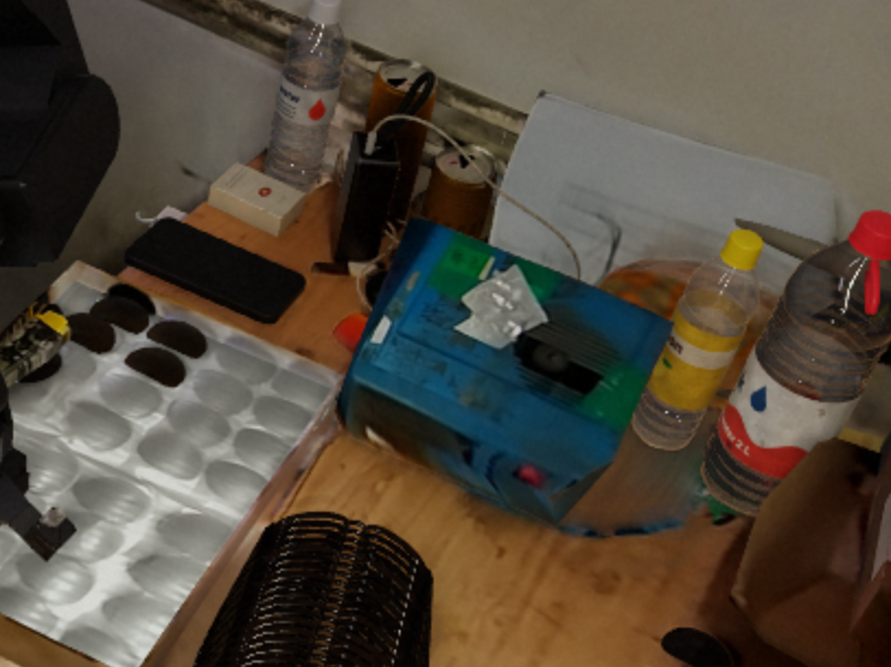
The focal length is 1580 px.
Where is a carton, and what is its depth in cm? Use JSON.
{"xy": [804, 534], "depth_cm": 129.1}
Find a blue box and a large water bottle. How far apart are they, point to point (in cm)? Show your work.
Blue box: pixel (414, 350), depth ≈ 138.9 cm
Large water bottle: pixel (802, 359), depth ≈ 132.0 cm
Offset across the image ≈ 31.6 cm
Depth offset = 138.9 − 132.0 = 6.9 cm
Total distance = √(offset across the image² + depth offset²) = √(31.6² + 6.9²) = 32.3 cm
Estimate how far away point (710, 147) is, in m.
1.526
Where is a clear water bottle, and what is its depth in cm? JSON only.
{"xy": [294, 97], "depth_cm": 162.4}
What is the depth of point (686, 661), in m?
1.299
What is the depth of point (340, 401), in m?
1.417
